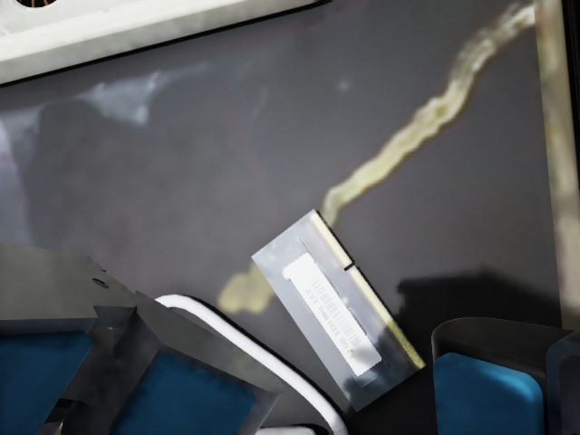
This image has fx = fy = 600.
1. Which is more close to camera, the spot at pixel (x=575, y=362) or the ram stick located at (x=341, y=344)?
The spot at pixel (x=575, y=362).
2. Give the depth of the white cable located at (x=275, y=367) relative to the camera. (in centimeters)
21.7 cm.
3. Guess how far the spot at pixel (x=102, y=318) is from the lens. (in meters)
0.092 m.
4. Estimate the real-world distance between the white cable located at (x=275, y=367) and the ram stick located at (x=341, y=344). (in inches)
1.0 in.
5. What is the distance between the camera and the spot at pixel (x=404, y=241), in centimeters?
21.4 cm.
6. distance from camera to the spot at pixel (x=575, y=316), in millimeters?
197 mm.
